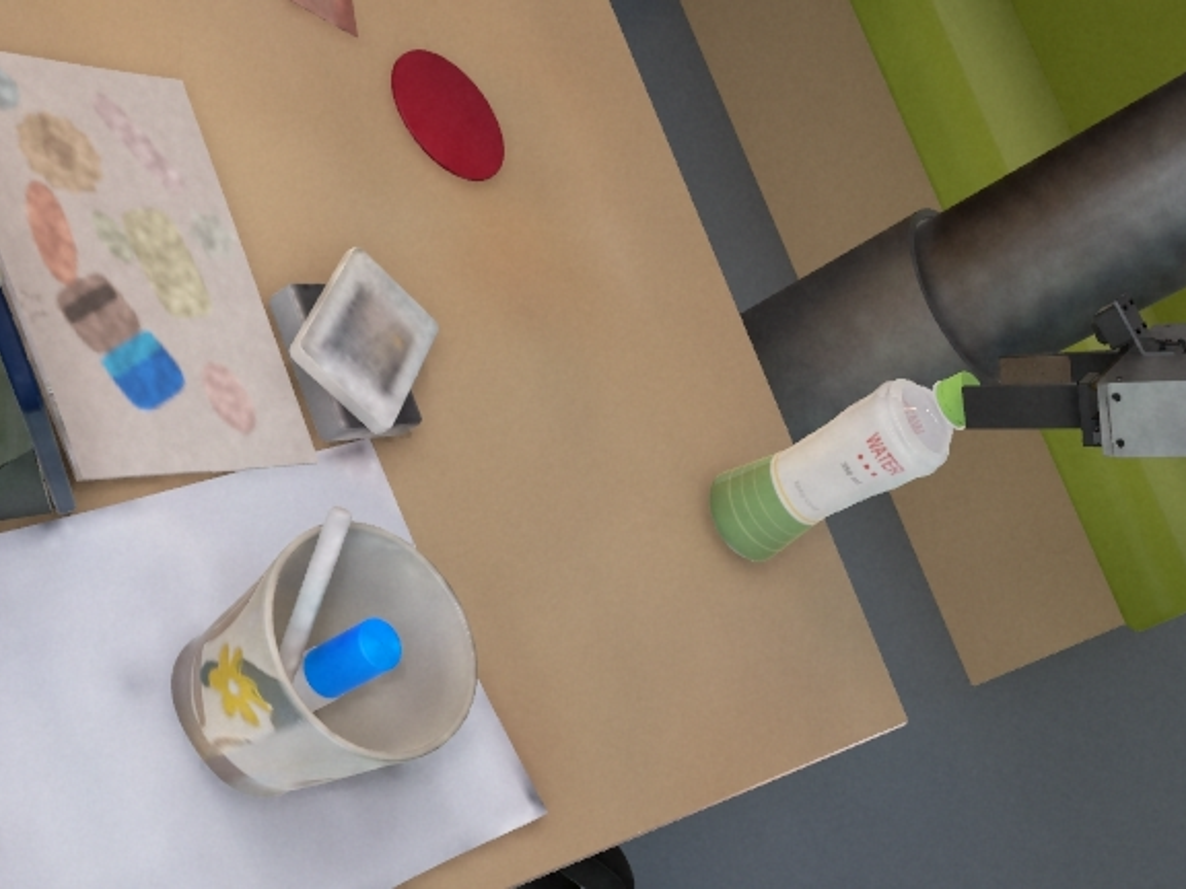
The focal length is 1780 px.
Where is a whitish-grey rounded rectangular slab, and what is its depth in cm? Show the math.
Location: (377, 371)
Opposite edges: (319, 297), (413, 383)
Apparent size = sqrt((413 - 319)^2 + (383 - 297)^2) = 127 px
Physical size: about 6.7 cm
Depth = focal length * physical size / apparent size = 1780 * 6.7 / 127 = 93.9 cm
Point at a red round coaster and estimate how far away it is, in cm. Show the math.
Location: (427, 93)
Opposite edges: (405, 52), (489, 178)
Apparent size = sqrt((489 - 405)^2 + (178 - 52)^2) = 151 px
Physical size: about 9.3 cm
Depth = focal length * physical size / apparent size = 1780 * 9.3 / 151 = 109.6 cm
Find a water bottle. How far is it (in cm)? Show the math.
Location: (855, 461)
Opposite edges: (815, 431), (855, 504)
Apparent size = sqrt((855 - 815)^2 + (504 - 431)^2) = 83 px
Physical size: about 5.3 cm
Depth = focal length * physical size / apparent size = 1780 * 5.3 / 83 = 113.7 cm
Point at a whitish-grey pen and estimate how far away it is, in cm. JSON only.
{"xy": [324, 546], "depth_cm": 74.9}
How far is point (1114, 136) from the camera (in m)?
1.247
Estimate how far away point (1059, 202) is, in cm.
125.9
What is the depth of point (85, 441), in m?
0.787
